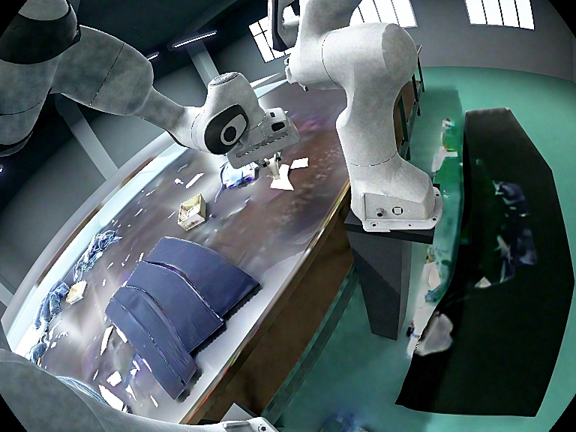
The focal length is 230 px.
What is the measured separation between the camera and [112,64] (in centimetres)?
20.1

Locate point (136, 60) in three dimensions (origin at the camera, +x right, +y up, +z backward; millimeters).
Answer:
(-212, 218, -227)

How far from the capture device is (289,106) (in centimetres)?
158.5

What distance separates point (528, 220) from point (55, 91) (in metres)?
1.948

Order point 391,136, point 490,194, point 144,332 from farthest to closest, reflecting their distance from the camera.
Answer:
point 490,194 > point 144,332 > point 391,136

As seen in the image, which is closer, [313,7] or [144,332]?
[313,7]

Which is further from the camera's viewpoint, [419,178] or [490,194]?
[490,194]

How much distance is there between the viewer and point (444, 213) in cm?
137.9

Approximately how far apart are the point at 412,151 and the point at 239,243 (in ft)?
6.773

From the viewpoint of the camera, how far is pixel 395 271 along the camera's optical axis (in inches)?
22.40

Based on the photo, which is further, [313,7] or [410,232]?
[410,232]

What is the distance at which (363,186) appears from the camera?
444mm

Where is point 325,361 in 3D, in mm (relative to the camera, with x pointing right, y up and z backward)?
(190, -742, -1024)

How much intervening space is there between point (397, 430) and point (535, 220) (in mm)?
1436

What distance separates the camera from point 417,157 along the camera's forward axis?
6.343 ft

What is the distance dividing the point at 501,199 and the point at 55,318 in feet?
9.411

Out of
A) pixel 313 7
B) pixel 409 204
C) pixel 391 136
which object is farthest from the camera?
pixel 409 204

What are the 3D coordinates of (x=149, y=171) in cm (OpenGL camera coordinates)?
(-129.1, 41.6, -188.8)

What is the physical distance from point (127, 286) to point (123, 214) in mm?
936

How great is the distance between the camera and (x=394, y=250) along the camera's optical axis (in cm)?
51.2

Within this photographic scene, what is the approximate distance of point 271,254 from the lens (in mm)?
566

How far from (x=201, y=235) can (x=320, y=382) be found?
905 mm

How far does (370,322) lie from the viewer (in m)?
0.927
